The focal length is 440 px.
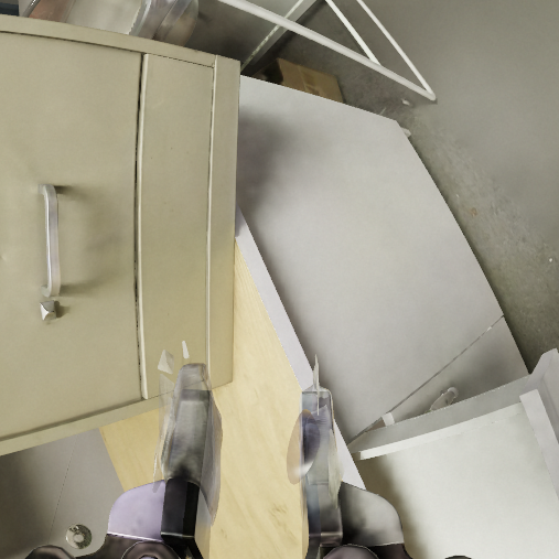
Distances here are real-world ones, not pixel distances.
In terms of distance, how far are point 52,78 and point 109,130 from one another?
73mm

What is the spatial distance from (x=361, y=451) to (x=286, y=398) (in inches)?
4.42

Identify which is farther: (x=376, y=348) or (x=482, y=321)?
(x=482, y=321)

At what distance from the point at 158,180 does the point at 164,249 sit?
0.070 m

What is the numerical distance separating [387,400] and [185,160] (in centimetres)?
40.6

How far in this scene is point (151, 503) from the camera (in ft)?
0.268

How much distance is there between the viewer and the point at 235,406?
539mm

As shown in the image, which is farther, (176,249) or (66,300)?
(176,249)

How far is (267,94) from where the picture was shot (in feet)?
2.460

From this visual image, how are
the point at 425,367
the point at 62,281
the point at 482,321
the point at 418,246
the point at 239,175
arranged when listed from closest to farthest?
1. the point at 62,281
2. the point at 239,175
3. the point at 425,367
4. the point at 418,246
5. the point at 482,321

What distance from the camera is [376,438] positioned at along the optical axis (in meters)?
0.512

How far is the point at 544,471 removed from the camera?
406mm

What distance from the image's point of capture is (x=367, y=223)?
761 millimetres

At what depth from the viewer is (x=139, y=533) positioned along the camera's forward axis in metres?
0.076

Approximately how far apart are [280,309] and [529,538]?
1.407 feet

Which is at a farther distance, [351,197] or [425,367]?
[351,197]

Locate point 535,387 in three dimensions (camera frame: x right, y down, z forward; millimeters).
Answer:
(217, 95, 325)

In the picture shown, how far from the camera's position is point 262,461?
1.702 ft

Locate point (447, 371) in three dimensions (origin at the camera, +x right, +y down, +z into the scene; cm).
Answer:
(29.0, 16.2, 71.7)

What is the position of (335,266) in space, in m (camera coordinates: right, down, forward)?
(0.082, -0.019, 0.639)

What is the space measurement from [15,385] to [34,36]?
0.301 m

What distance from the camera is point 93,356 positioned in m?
0.390

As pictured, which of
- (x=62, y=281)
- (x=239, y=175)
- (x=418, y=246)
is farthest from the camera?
(x=418, y=246)
